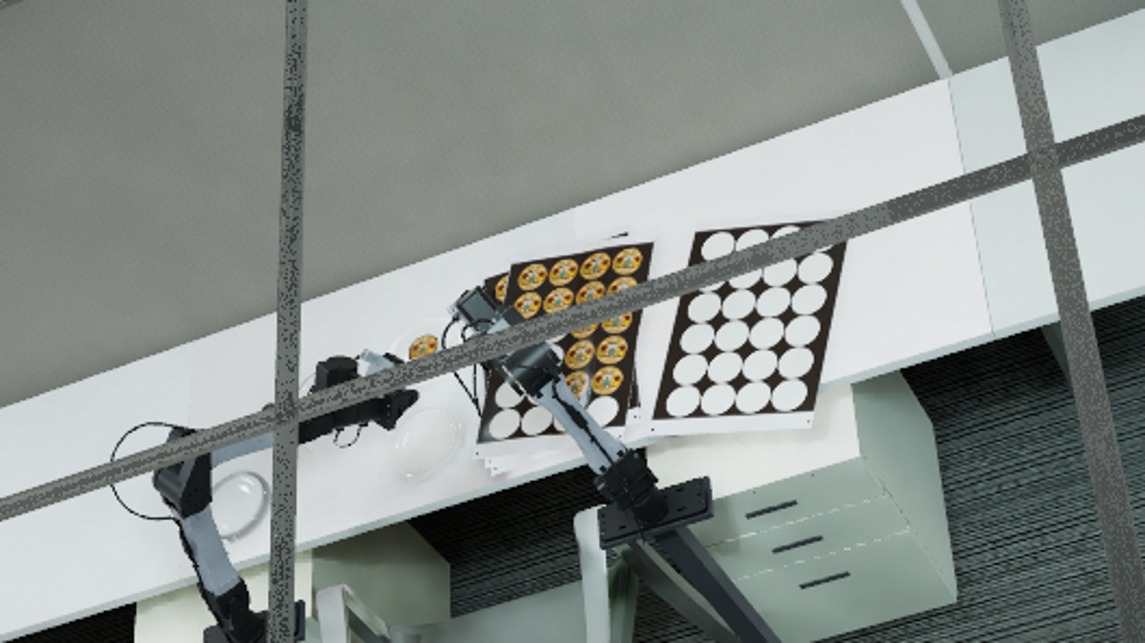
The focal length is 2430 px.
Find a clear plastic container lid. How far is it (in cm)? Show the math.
Position in the image: (420, 451)
Endpoints: (396, 471), (454, 413)
Apparent size = √((454 − 396)² + (471 − 413)²) = 82 px
True size ≈ 15.1 cm
Depth = focal length × true size ÷ apparent size = 2430 × 15.1 ÷ 82 = 447.5 cm
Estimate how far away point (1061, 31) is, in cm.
431.3
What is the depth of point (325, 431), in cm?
425.9
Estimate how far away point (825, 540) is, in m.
4.436
